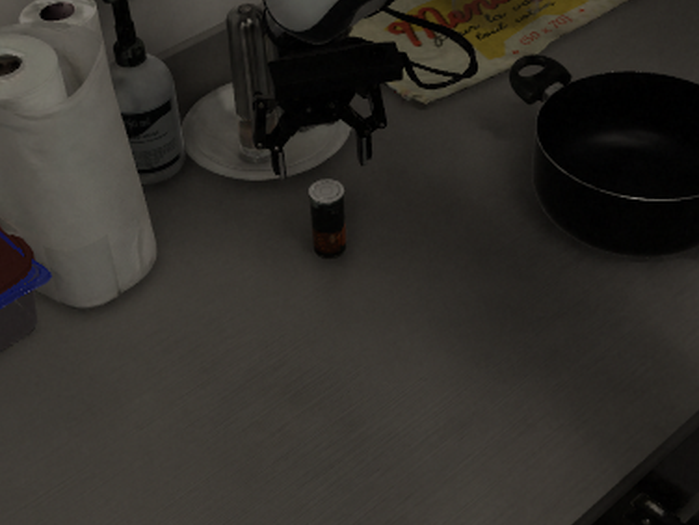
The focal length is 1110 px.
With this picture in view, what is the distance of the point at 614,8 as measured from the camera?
167.9cm

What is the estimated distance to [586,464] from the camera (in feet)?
3.594

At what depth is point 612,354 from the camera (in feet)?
3.917

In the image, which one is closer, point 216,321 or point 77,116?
point 77,116

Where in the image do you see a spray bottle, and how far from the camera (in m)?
(155,133), 1.365 m

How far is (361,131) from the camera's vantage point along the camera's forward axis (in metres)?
1.213

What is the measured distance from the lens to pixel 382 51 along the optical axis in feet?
3.563

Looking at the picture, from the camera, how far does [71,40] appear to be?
1174 mm

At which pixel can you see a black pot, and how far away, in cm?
[655,196], 136.9 cm

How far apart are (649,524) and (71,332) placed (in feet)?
2.108

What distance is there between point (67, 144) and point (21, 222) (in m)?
0.144

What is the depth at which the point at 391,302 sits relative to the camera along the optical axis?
1257 mm

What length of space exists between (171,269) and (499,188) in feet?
1.368

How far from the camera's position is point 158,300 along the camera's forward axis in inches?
49.94

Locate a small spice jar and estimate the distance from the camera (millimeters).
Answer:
[333,231], 1278 millimeters

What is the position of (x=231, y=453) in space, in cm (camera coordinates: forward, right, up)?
(111.3, -11.8, -19.0)

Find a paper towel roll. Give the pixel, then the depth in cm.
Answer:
(67, 159), 111.0 cm

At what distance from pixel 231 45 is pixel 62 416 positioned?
0.481 meters

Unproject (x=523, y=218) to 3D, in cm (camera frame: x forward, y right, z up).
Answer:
(135.1, 20.8, 5.3)
